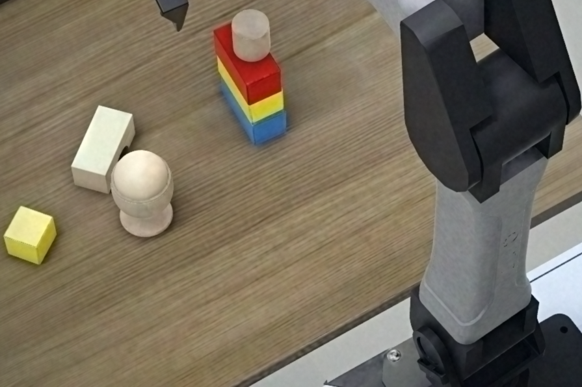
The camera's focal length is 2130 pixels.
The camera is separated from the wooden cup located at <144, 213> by 1.6 m.
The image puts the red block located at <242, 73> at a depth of 1.7 m.
